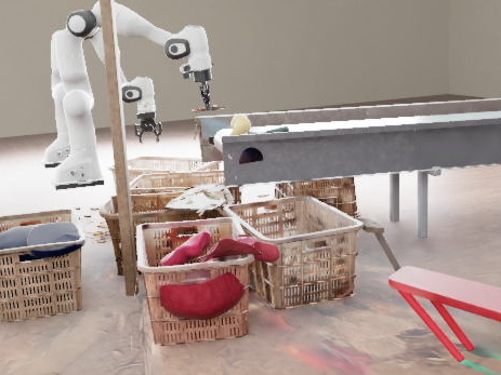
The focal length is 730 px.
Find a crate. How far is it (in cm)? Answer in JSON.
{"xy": [193, 331], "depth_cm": 231.0}
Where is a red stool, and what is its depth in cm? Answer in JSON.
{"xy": [455, 293], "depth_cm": 205.4}
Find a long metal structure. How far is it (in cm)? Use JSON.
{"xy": [456, 106], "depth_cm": 362.7}
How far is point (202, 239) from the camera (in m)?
2.353
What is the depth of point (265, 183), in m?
2.928
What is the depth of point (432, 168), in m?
3.100
